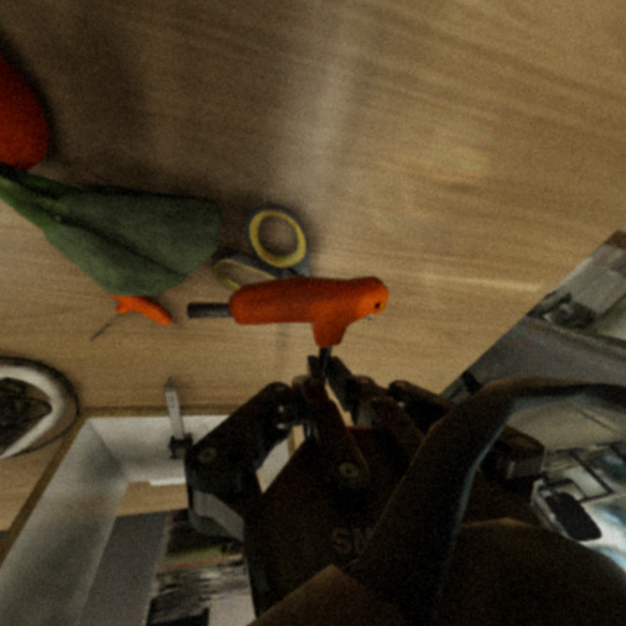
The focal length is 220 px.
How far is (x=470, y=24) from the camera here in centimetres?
14.5

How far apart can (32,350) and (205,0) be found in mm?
347

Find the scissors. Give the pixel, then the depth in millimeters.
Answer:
(297, 264), 203 millimeters

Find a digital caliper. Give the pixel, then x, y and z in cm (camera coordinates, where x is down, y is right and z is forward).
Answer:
[177,446], at (22.7, -23.6, 35.5)

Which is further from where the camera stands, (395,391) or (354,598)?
(395,391)

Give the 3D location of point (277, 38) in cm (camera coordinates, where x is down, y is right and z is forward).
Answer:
(-16.1, -2.3, 12.6)

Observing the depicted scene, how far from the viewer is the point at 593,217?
0.266 meters

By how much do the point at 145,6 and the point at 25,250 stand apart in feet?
0.632

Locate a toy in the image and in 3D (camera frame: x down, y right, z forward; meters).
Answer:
(141, 237), at (-0.052, -0.120, 0.139)

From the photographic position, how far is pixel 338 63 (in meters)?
0.139

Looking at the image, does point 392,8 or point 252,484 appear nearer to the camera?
point 252,484

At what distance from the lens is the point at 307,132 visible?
157 millimetres

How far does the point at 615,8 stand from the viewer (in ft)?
0.521

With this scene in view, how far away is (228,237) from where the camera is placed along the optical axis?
189 millimetres

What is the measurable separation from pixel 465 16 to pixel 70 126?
0.830 ft

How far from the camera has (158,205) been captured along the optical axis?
5.25 inches

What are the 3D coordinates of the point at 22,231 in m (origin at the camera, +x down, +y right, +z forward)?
(-0.064, -0.230, 0.148)

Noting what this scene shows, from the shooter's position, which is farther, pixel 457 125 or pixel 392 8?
pixel 457 125

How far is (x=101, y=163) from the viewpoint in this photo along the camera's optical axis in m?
0.137

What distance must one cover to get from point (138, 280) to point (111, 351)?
0.484 feet
